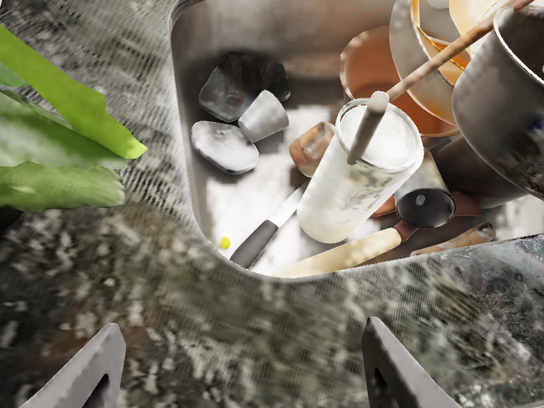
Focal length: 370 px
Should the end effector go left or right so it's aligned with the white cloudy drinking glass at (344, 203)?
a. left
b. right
b.
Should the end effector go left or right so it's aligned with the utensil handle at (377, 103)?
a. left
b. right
b.
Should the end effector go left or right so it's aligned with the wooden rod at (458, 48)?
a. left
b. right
b.
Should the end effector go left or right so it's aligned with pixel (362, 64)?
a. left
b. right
b.
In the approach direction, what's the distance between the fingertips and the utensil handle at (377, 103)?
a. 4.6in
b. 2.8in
a.
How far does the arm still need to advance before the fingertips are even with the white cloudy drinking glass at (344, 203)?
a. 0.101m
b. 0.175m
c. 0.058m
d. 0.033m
b.
